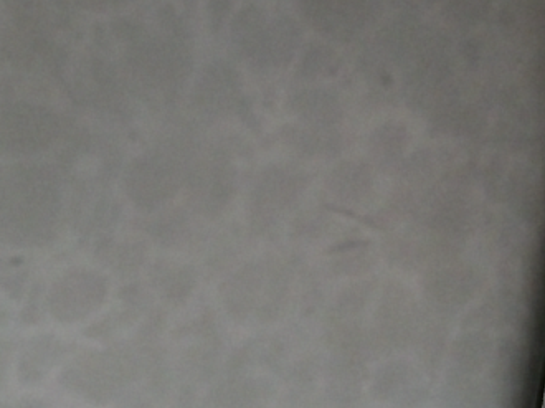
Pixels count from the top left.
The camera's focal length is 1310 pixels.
depth reading for the point at column 38, row 398 - 23.8 cm
closest to lens, the point at column 529, row 365 or the point at column 223, row 101 - The point at column 223, row 101
point-to-point distance the point at column 223, row 101–the point at column 458, row 30 - 4.6 cm
the point at column 458, row 30 z distance from camera - 24.0 cm
sensor-to-point at column 375, row 195 distance - 24.6 cm
depth to the point at column 111, row 228 - 23.1 cm
